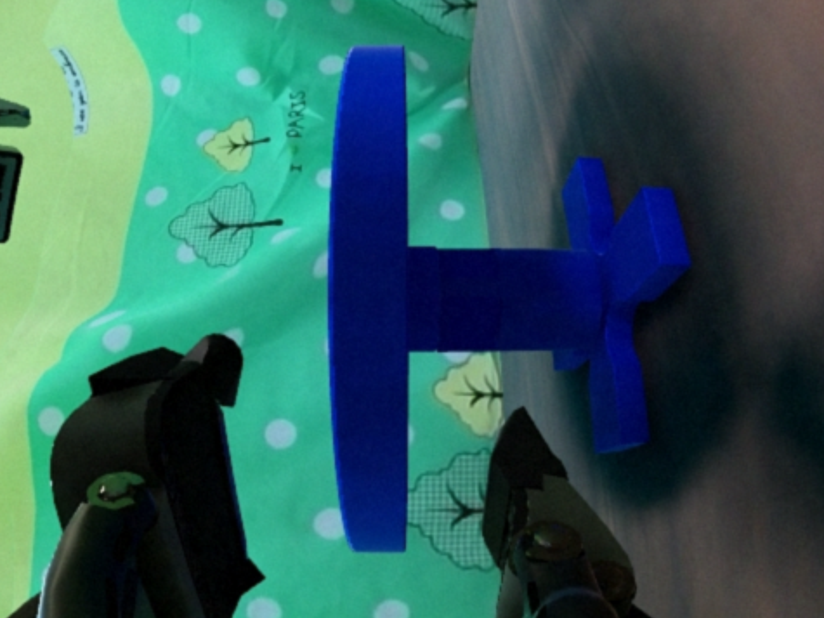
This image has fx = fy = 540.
The alignment correction needed for the blue round disc seen at (396, 295) in the end effector's frame is 0.6 cm right and 3.3 cm up.
Lining my fingers up with the surface at (653, 452) takes a sideways move of 10.1 cm right.
In the gripper's forward direction, the gap from the tips to the surface at (653, 452) measures 4.6 cm.
To face the blue column seen at (540, 292) head-on, the hand should translate 6.0 cm right and 0.9 cm up.
For the tool tip to get to the surface at (729, 323), move it 10.2 cm right, 2.1 cm up and 1.9 cm forward.
The planar move that aligns the end effector with the surface at (340, 322) is 0.6 cm left and 2.7 cm up.
